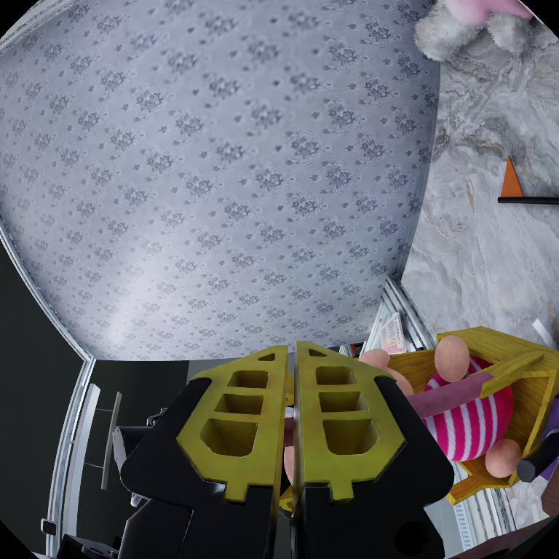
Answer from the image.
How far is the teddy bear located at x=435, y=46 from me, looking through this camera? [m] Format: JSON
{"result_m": 0.192}
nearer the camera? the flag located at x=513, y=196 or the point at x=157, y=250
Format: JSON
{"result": "flag located at x=513, y=196"}
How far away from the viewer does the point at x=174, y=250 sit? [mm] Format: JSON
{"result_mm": 503}
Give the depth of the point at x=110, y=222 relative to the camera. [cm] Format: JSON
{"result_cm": 43.9}
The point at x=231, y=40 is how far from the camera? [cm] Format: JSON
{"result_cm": 26.7}
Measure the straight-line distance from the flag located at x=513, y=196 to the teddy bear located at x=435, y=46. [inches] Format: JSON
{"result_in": 8.9}
